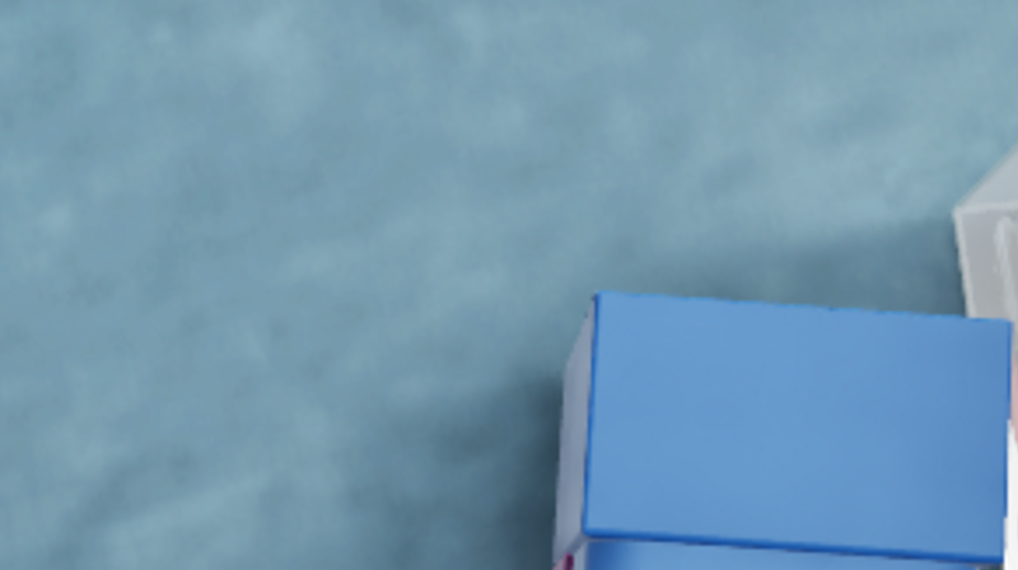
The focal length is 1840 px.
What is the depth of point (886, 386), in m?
0.273
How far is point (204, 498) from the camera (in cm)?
33.1
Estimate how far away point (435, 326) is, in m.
0.336
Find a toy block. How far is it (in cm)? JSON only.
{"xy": [708, 564], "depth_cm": 27.0}
